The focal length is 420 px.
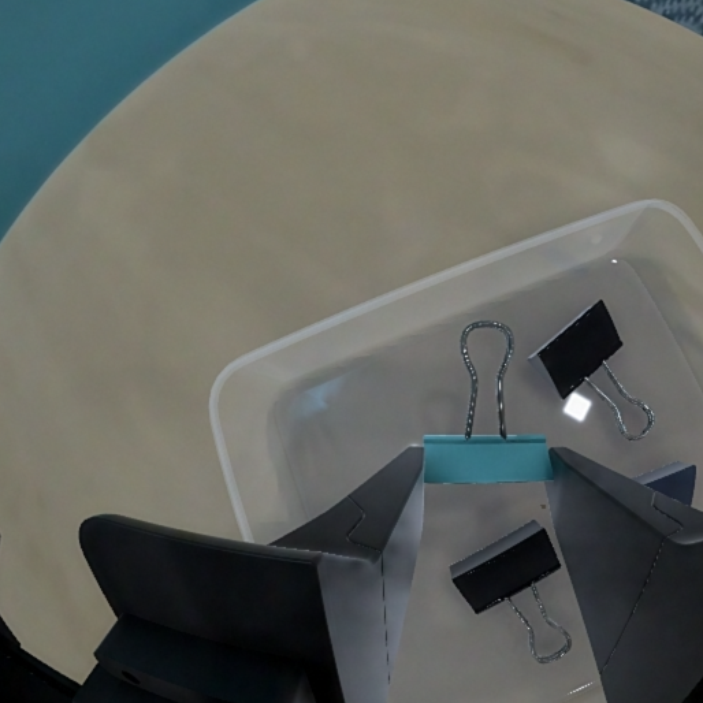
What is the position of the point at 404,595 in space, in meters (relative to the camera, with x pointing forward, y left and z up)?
(0.071, -0.009, -0.047)

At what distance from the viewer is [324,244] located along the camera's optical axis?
17.7 centimetres

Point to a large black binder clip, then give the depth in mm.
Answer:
(568, 361), 125 mm

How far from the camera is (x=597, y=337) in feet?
0.409

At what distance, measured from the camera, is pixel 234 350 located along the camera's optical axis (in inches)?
6.72

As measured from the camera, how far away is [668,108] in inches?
6.33

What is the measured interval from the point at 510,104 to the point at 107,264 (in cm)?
23.9

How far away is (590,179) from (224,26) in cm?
34.6

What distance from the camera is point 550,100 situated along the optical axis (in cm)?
17.8

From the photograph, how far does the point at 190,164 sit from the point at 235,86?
75mm

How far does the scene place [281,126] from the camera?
0.699ft

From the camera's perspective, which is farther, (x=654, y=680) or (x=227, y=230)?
(x=227, y=230)

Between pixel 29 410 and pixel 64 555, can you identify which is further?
pixel 29 410

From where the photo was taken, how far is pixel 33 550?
169 millimetres

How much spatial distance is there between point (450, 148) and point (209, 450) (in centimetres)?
17.2

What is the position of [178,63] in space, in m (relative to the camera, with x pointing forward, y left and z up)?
(0.285, 0.161, 0.247)

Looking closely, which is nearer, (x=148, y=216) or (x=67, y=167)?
(x=148, y=216)

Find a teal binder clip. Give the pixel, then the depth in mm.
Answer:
[446,457], 97 mm

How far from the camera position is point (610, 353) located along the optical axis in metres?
0.126
